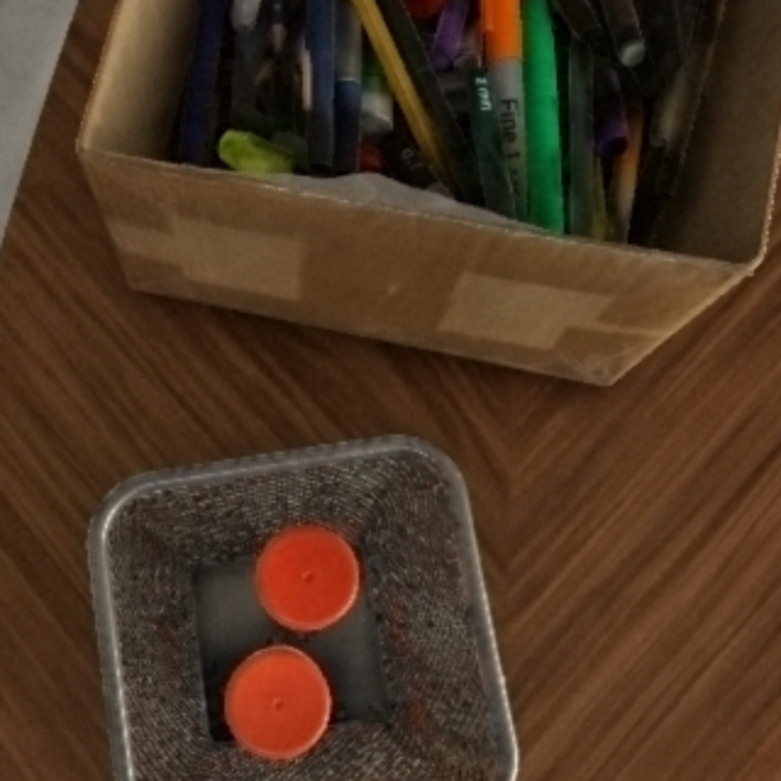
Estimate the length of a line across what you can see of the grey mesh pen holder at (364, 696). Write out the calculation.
Actual size: about 9.9 cm
Edge pixels: (102, 685), (492, 620)
Size in the image = sqrt((492 - 102)^2 + (685 - 620)^2) = 395 px
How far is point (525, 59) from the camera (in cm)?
32.1
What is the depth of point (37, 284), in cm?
35.9
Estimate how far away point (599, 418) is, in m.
0.347
